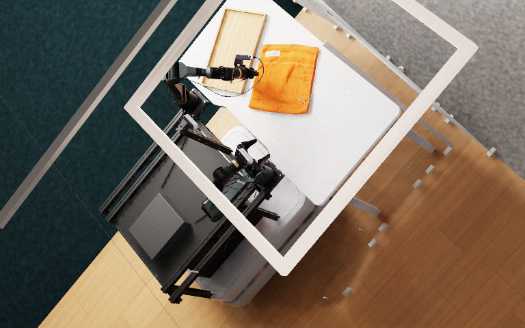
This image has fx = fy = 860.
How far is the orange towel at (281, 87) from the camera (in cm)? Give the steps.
Actual span ~ 35.5 cm
Edge pixels: (277, 112), (289, 44)
Span in the image = sqrt((289 - 277)**2 + (112 - 44)**2) = 69 px
Depth = focal length * actual span / span in the image = 860 * 35.5 / 69 = 442.5 cm
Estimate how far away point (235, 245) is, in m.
4.66
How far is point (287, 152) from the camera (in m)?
4.20
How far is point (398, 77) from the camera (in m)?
4.83
